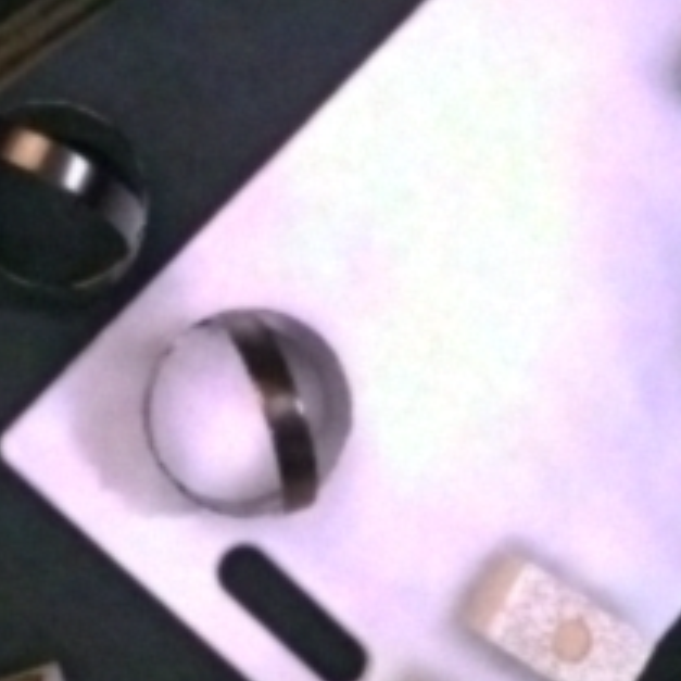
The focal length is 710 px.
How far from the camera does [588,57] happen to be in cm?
34.4

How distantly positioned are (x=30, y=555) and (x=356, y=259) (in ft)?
0.58

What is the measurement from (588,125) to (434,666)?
24.2 centimetres

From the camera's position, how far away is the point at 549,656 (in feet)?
0.97

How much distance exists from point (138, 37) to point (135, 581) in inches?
8.56

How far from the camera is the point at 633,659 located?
309mm

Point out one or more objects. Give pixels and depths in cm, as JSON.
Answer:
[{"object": "large biscuit cutter", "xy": [327, 454], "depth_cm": 27.4}]

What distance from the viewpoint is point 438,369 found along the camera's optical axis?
1.026 ft

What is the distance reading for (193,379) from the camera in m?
0.28

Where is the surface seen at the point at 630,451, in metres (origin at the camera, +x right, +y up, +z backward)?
(0.124, -0.053, -0.340)

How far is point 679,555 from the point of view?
0.34 metres

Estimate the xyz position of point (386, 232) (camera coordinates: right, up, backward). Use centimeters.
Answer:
(1.5, 4.2, -30.9)

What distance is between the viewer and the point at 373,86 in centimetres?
31.1

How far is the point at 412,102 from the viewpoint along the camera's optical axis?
316mm
